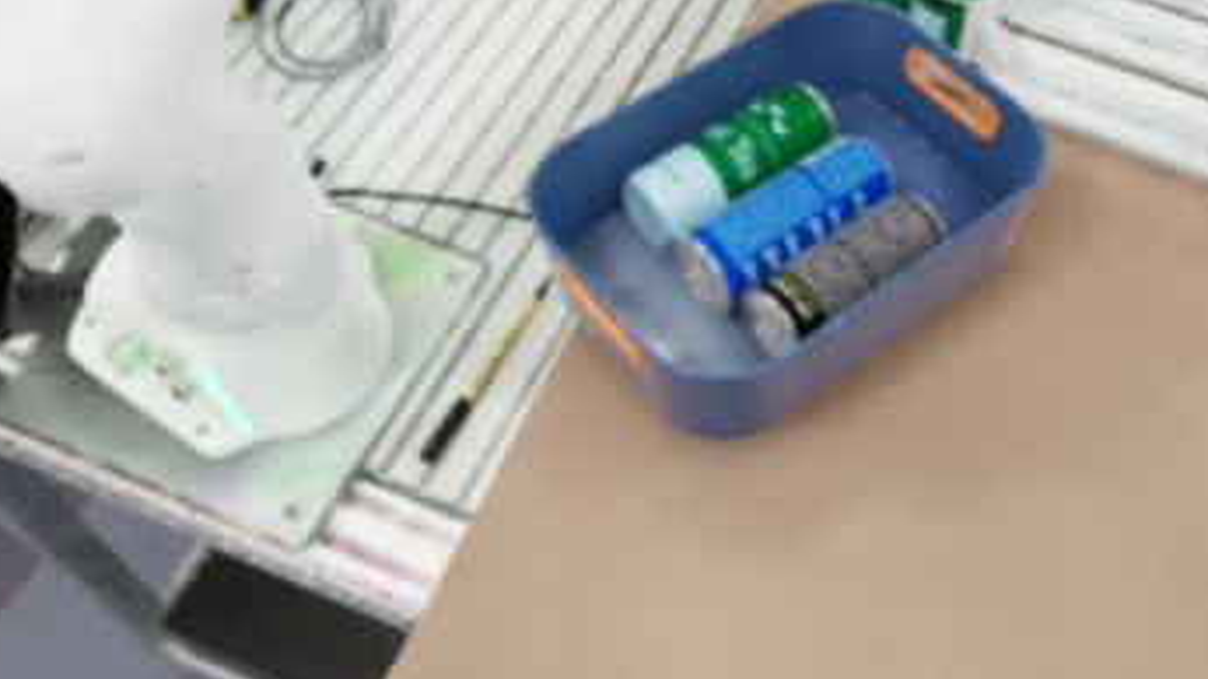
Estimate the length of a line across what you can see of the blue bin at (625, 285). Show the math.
Real size ≈ 29.2 cm
Edges: (592, 335), (972, 66)
Size in pixels = √((972 - 592)² + (335 - 66)²) = 466 px
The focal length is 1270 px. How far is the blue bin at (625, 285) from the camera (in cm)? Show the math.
Depth = focal length × real size / size in pixels = 1270 × 29.2 / 466 = 79.6 cm
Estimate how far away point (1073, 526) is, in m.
0.695
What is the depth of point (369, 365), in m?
0.874
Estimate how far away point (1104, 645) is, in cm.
65.5
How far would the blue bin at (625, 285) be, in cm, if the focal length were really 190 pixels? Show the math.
Depth = focal length × real size / size in pixels = 190 × 29.2 / 466 = 11.9 cm
